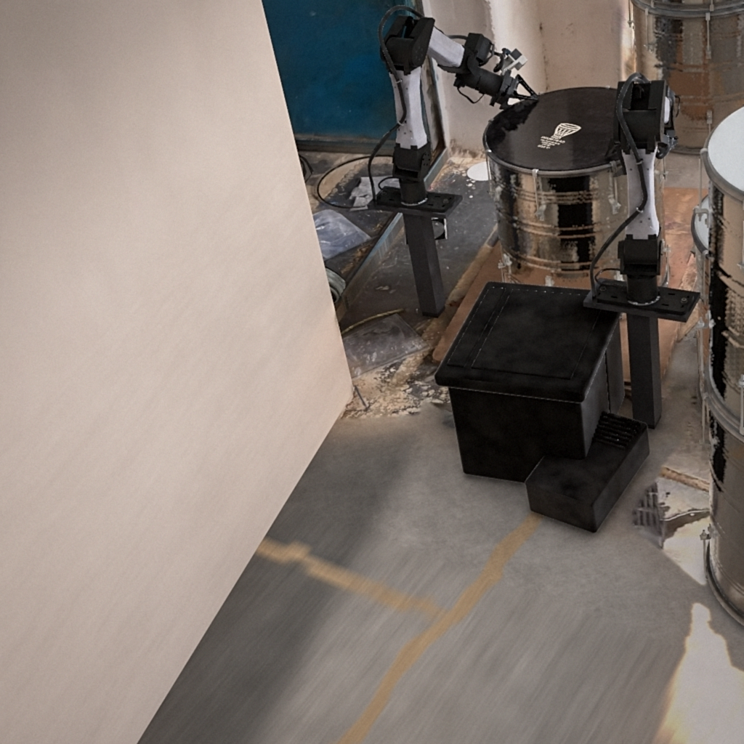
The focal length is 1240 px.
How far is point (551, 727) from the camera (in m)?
2.223
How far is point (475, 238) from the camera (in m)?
3.560
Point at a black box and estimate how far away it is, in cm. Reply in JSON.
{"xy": [524, 397], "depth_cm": 255.8}
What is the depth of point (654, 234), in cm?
249.7
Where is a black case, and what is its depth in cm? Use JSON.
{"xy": [585, 484], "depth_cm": 255.6}
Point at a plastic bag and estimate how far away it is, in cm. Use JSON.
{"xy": [384, 335], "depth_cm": 324.7}
